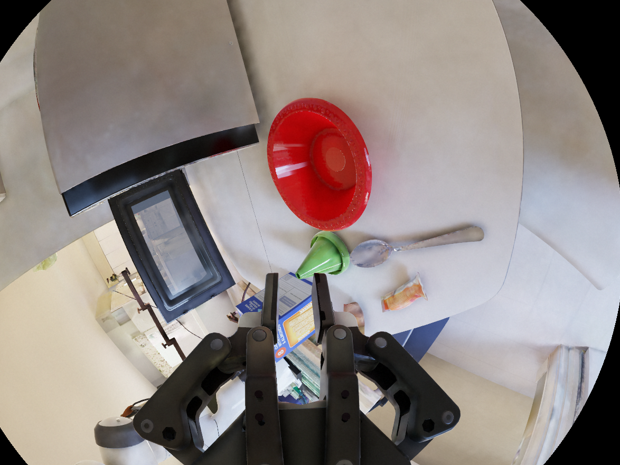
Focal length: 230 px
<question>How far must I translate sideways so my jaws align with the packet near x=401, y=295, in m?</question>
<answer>0.137 m right</answer>
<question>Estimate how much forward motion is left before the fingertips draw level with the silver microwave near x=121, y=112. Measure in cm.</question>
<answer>14.6 cm</answer>
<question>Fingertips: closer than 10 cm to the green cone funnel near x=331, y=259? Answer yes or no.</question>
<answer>no</answer>
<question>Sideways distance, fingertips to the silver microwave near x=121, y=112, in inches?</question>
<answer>7.7 in left</answer>
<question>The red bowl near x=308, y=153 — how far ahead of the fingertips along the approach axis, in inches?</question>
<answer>8.0 in</answer>
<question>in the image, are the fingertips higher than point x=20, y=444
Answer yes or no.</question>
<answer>yes</answer>
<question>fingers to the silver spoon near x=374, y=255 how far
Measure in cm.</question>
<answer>17.0 cm</answer>
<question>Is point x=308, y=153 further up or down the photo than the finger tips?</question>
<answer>up</answer>
